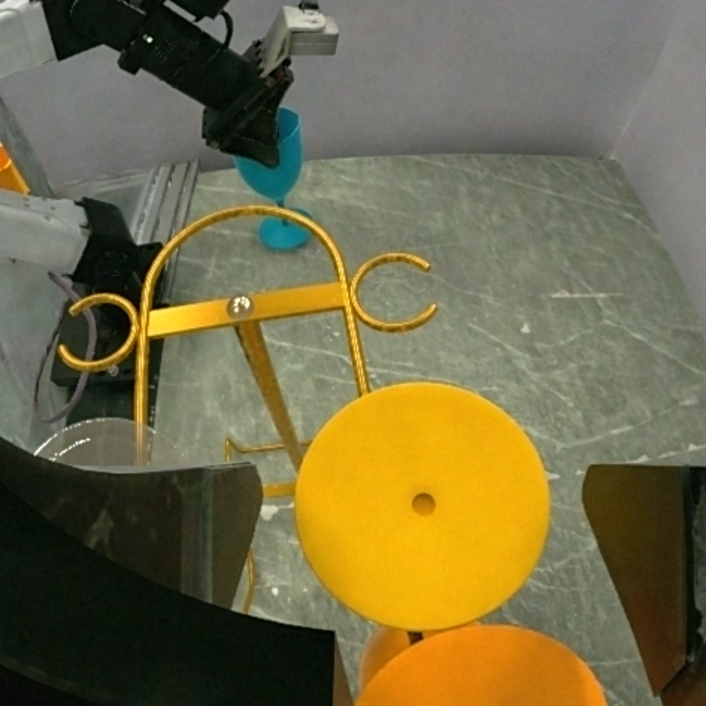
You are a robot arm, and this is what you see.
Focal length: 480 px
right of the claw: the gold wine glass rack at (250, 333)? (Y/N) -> N
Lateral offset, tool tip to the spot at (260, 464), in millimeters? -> left: 151mm
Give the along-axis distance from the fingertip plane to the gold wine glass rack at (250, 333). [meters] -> ~0.066m
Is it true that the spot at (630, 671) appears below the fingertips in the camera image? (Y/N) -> Y
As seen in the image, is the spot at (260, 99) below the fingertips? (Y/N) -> N
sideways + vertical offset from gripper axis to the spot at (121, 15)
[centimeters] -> left: 20.9cm and up: 16.0cm
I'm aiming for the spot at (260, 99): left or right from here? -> left
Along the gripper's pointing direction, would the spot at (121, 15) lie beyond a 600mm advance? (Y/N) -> N
